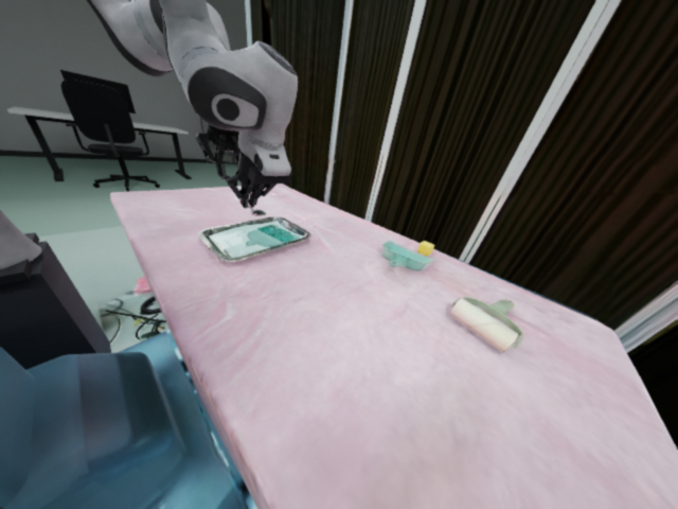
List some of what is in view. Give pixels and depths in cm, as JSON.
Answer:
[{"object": "steel tray", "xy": [202, 235], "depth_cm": 50.1}, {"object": "pale green rectangle", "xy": [235, 245], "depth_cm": 49.7}, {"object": "green brush", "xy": [269, 232], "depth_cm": 59.1}]

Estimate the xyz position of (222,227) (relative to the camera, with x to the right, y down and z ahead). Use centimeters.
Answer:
(-32.4, -7.5, 55.9)

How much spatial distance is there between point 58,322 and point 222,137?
51.3 cm

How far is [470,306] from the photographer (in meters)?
0.383

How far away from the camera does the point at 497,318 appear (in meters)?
0.404

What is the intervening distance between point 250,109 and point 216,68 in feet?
0.194

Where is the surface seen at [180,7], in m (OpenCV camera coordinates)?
(-0.230, -0.358, 0.291)

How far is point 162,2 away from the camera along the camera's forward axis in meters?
0.283

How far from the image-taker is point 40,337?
383mm

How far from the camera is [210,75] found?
0.281 meters

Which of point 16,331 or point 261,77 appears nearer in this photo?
point 261,77

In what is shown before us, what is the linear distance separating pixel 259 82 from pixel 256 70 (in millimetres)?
14

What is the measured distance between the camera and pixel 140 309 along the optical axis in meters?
1.122

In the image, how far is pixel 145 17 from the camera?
1.153ft

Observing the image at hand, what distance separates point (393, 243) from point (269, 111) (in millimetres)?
497

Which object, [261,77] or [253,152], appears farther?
[253,152]

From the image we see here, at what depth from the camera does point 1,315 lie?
0.338 metres
